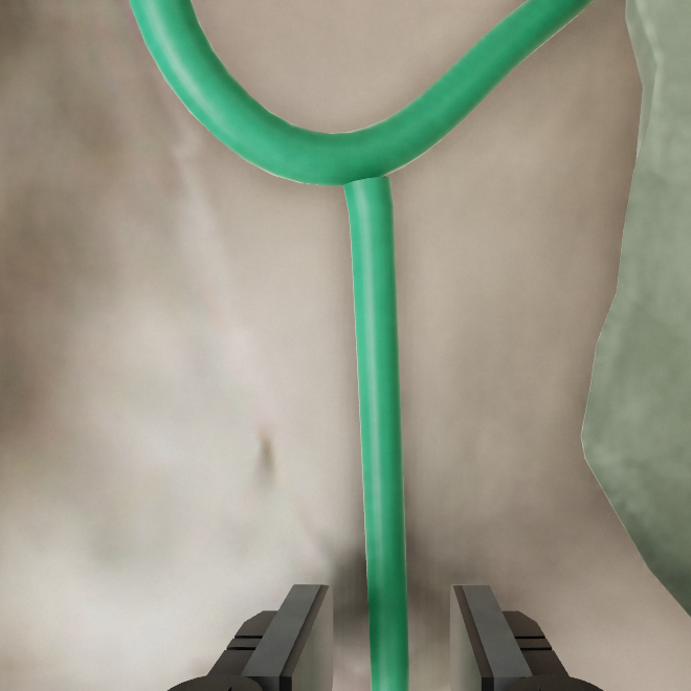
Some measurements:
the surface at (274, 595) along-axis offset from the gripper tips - 0.012 m.
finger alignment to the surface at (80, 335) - Left by 0.057 m; up by 0.056 m.
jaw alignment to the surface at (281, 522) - Left by 0.021 m; up by 0.020 m.
